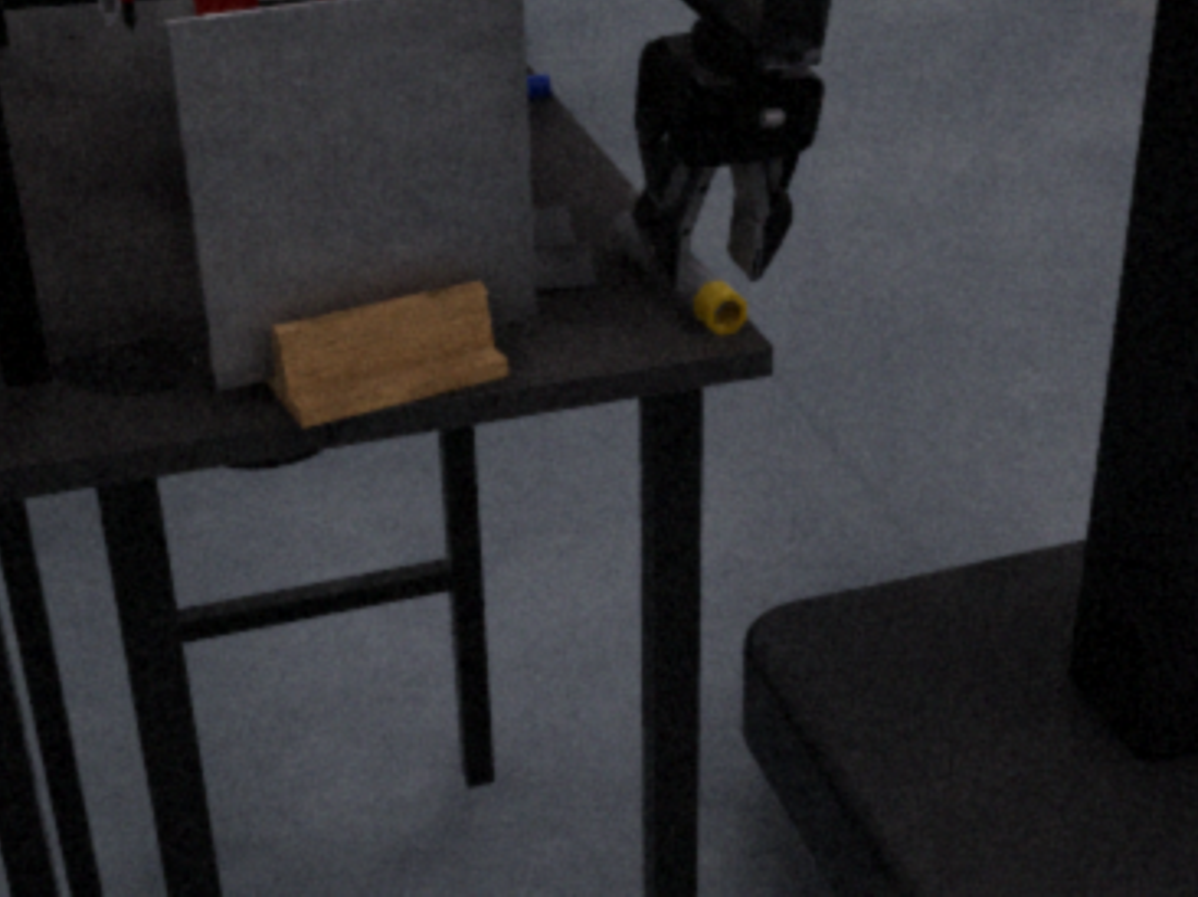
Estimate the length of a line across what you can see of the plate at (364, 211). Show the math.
Physical span ≈ 17.3 cm
Edges: (190, 205), (530, 160)
Span in pixels = √((530 - 190)² + (205 - 160)²) = 343 px
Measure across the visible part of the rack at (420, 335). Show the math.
Physical span ≈ 5.2 cm
Edges: (369, 304), (395, 405)
Span in pixels = √((395 - 369)² + (405 - 304)²) = 104 px
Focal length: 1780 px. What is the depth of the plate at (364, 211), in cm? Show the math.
Distance = focal length × physical span / span in pixels = 1780 × 17.3 / 343 = 89.8 cm
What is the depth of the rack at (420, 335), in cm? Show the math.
Distance = focal length × physical span / span in pixels = 1780 × 5.2 / 104 = 89.0 cm
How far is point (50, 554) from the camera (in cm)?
226.5
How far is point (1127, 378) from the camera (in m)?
1.569
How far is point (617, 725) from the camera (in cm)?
200.2
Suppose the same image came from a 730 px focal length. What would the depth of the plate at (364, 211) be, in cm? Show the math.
Distance = focal length × physical span / span in pixels = 730 × 17.3 / 343 = 36.8 cm
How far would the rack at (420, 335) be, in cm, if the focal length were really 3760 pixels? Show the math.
Distance = focal length × physical span / span in pixels = 3760 × 5.2 / 104 = 188.0 cm
